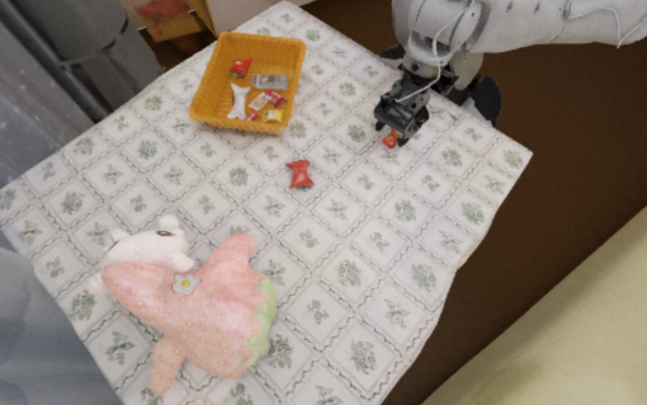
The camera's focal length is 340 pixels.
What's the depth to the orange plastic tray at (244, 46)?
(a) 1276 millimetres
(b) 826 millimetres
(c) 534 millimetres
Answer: b
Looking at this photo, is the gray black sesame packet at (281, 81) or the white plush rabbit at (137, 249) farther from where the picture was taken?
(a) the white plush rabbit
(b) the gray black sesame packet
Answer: b
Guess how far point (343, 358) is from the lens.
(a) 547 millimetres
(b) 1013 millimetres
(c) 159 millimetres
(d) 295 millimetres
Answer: a
